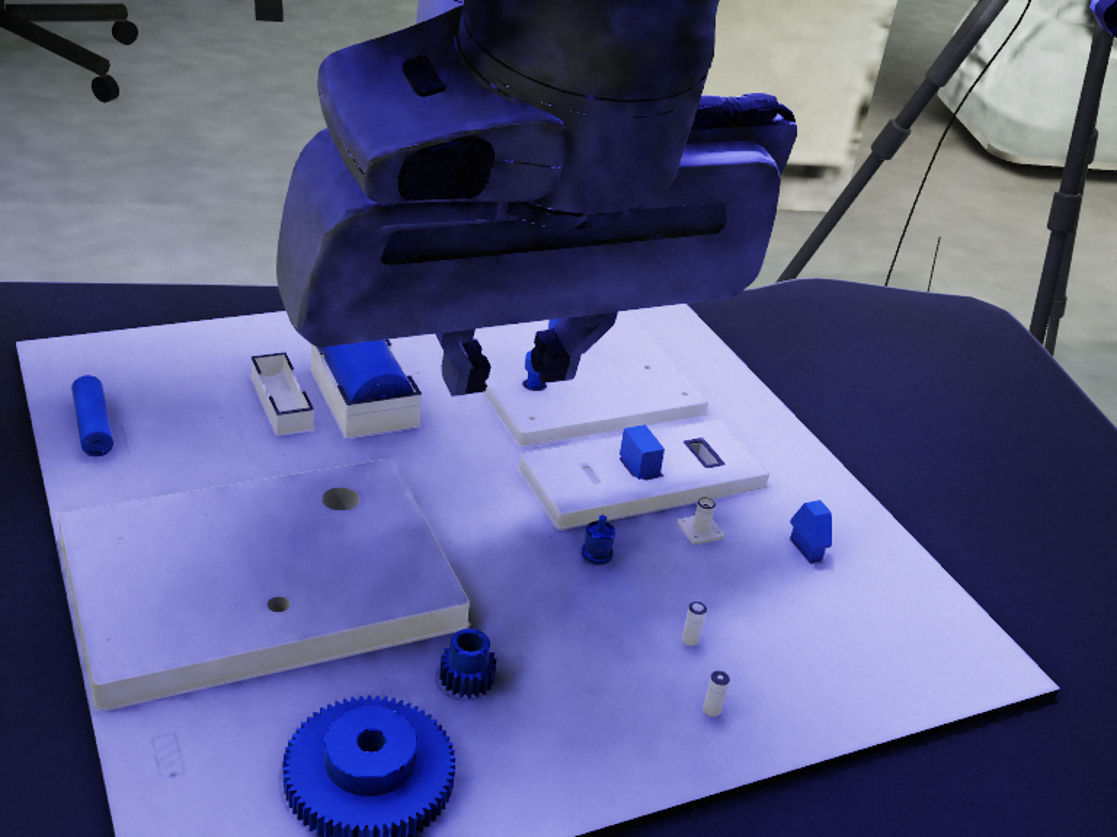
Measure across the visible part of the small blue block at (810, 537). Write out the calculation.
Physical size ≈ 3.0 cm
Edges: (810, 501), (810, 563)
Size in pixels = 563 - 501 = 62 px
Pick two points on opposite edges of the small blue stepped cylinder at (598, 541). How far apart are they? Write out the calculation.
Physical size ≈ 2.4 cm
Edges: (594, 564), (604, 515)
Size in pixels = √((604 - 594)² + (564 - 515)²) = 50 px
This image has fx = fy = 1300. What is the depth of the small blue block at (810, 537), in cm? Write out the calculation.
Distance from the camera = focal length · physical size / size in pixels = 1300 · 3.0 / 62 = 62.9 cm
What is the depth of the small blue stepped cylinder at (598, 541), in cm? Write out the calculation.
Distance from the camera = focal length · physical size / size in pixels = 1300 · 2.4 / 50 = 62.4 cm
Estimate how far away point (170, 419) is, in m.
0.65
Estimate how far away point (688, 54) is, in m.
0.42
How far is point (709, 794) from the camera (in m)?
0.49
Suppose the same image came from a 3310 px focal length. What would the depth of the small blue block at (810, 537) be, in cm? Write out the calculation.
Distance from the camera = focal length · physical size / size in pixels = 3310 · 3.0 / 62 = 160.2 cm
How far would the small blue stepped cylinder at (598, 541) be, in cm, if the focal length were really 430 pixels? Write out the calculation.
Distance from the camera = focal length · physical size / size in pixels = 430 · 2.4 / 50 = 20.6 cm
